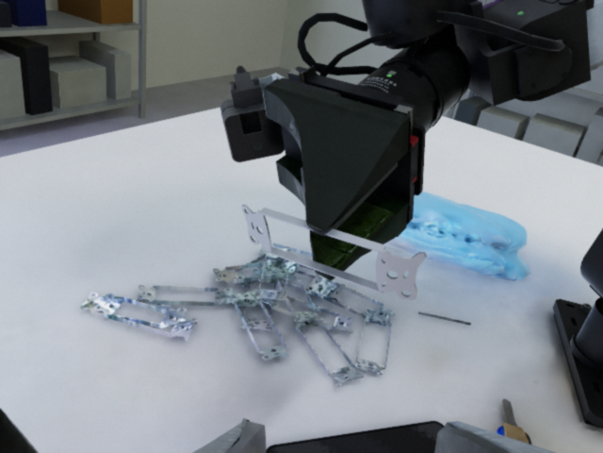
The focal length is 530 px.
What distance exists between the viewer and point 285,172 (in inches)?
14.55

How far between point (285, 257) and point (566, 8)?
0.819 feet

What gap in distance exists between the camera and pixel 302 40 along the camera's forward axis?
1.231 ft

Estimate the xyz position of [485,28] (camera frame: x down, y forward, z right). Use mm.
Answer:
(-120, 321, 112)

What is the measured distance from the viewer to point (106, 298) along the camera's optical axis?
549 millimetres

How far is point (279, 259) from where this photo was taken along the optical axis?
2.182 ft

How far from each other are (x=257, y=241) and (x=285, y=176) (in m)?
0.083

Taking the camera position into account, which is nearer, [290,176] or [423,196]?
[290,176]

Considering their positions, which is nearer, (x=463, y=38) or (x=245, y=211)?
(x=245, y=211)

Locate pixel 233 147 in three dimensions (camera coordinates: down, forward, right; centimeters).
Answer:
(-5.8, 39.1, -5.1)

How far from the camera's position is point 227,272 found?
0.627m

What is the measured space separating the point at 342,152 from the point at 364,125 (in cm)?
2.0

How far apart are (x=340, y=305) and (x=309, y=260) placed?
32.6 cm

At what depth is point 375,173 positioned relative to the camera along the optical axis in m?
0.280

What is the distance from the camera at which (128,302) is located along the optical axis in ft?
1.819

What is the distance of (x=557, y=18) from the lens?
35.1cm

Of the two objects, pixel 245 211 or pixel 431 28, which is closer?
pixel 245 211

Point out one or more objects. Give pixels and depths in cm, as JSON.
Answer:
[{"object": "metal bracket", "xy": [372, 368], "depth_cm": 52.8}]
